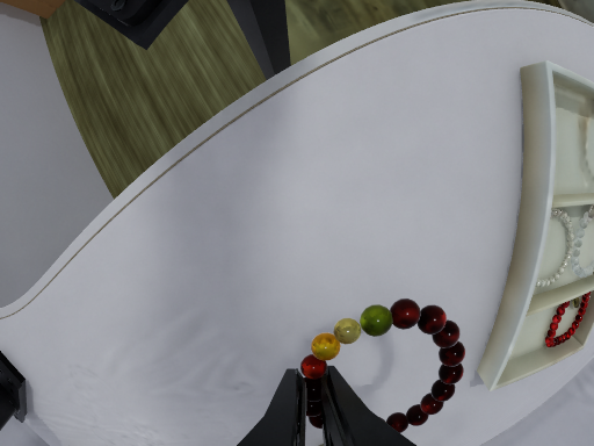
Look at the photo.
Of the dark red bead bracelet seen at column 376, row 324 and the clear bead bracelet seen at column 576, row 270, the more distant from the viewpoint is the clear bead bracelet.
Along the camera's viewing axis, the point at column 138, row 5 is 9 cm out.
In camera coordinates, the white bead bracelet seen at column 560, row 214 has a depth of 13 cm.
The distance from the camera to the point at column 309, row 401 is 9 cm.
